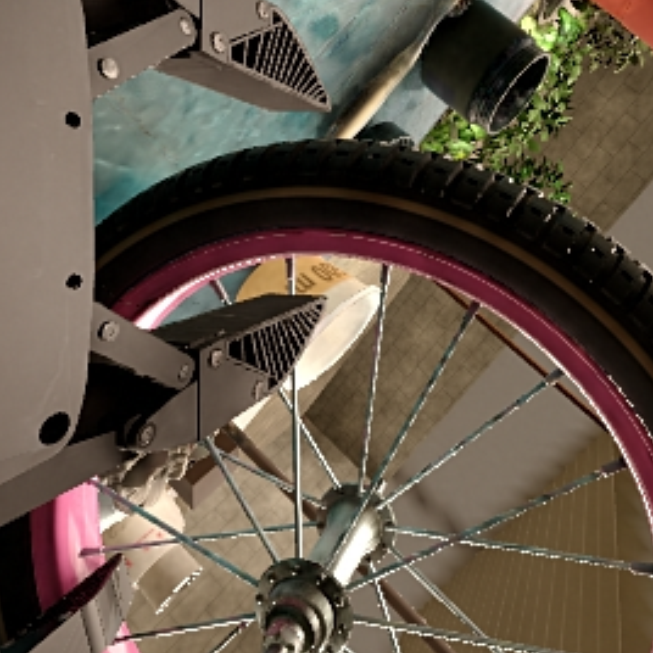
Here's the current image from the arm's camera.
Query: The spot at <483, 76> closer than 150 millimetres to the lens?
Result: no
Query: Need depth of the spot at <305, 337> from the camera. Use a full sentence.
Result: Looking through the camera, the spot at <305, 337> is about 185 millimetres away.
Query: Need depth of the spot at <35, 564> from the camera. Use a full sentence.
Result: The spot at <35, 564> has a depth from the camera of 329 millimetres.
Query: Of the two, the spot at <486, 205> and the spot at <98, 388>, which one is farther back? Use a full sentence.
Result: Of the spot at <486, 205> and the spot at <98, 388>, the more remote from the camera is the spot at <486, 205>.
